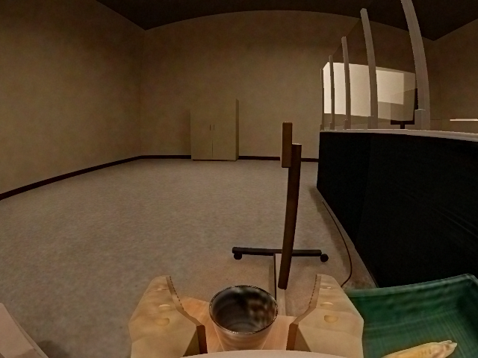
[request] What left-right shift would put the TCP in line with the point at <211, 328>? Use m. A rough figure will do.
[reply] left: 0.05 metres
[request] Quick sanity check: is the dark cup located at <246, 325> closer than 0.2 metres to the end effector tips?
[reply] yes
[request] How should the jaws travel relative to themselves to get to the point at <261, 320>? Use m. A rough figure will do.
[reply] right: 0.03 metres, then down: 0.09 metres, then forward: 0.08 metres
